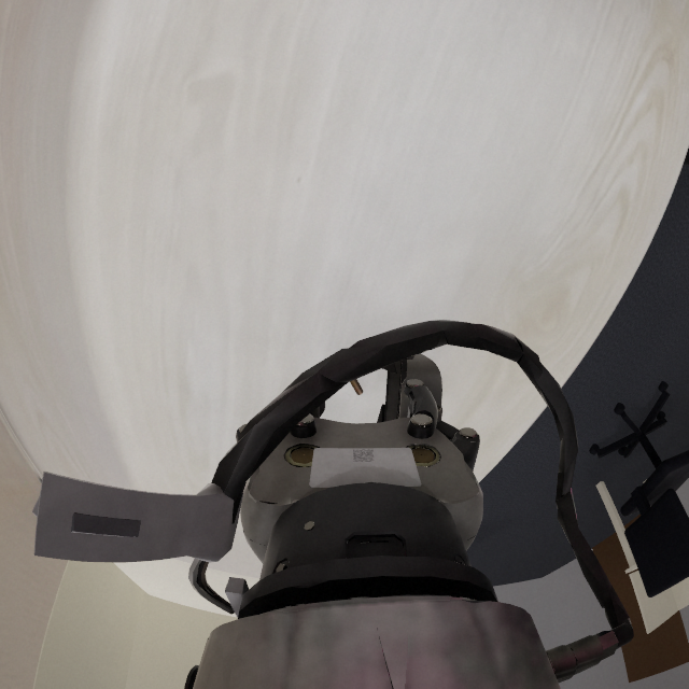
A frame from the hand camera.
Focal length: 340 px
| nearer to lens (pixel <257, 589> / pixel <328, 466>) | Pixel <257, 589>. |
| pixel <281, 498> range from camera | 86 millimeters. |
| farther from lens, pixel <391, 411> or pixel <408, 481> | Pixel <391, 411>. |
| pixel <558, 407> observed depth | 80 millimeters. |
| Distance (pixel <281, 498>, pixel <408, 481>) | 37 millimeters. |
